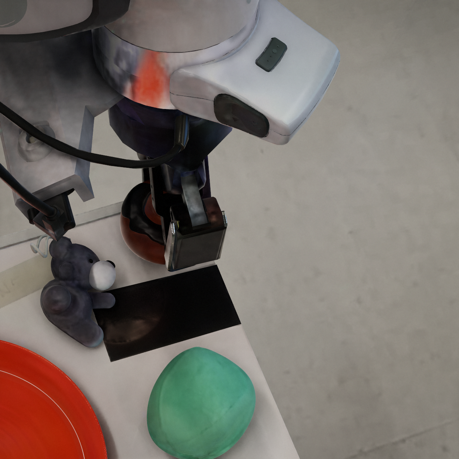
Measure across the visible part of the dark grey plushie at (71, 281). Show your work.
Physical size ~ 5.4 cm
Opposite edges: (49, 321), (90, 249)
Size in pixels = sqrt((90 - 49)**2 + (321 - 249)**2) = 83 px
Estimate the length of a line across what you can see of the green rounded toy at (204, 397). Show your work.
Physical size ~ 6.6 cm
Opposite edges: (175, 457), (225, 357)
Size in pixels = sqrt((225 - 175)**2 + (457 - 357)**2) = 112 px
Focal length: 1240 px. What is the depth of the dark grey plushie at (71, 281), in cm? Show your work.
Distance = focal length * physical size / size in pixels = 1240 * 5.4 / 83 = 80.7 cm
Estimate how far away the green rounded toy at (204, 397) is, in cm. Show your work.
Distance = focal length * physical size / size in pixels = 1240 * 6.6 / 112 = 73.1 cm
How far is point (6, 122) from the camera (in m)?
0.647
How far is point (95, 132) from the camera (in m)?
1.903
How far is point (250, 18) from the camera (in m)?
0.623
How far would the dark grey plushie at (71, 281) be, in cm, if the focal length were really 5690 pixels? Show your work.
Distance = focal length * physical size / size in pixels = 5690 * 5.4 / 83 = 370.2 cm
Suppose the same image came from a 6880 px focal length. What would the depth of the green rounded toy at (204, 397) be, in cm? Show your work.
Distance = focal length * physical size / size in pixels = 6880 * 6.6 / 112 = 405.4 cm
